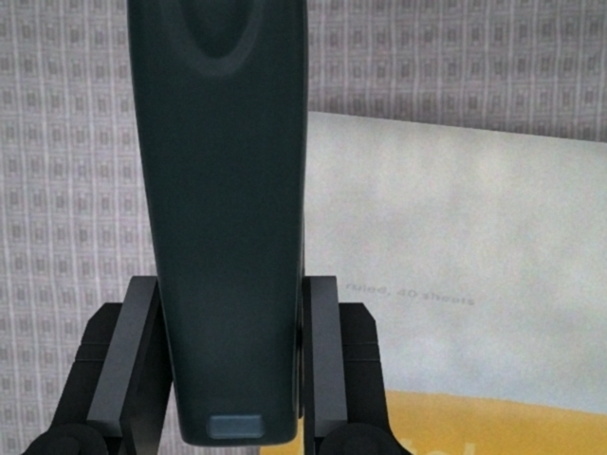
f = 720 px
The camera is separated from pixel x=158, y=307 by 0.132 m.
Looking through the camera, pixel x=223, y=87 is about 0.116 m away.
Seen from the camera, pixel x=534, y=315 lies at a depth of 0.250 m.
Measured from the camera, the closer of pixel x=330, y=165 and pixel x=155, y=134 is pixel x=155, y=134.
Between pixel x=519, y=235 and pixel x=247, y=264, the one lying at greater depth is pixel x=519, y=235.
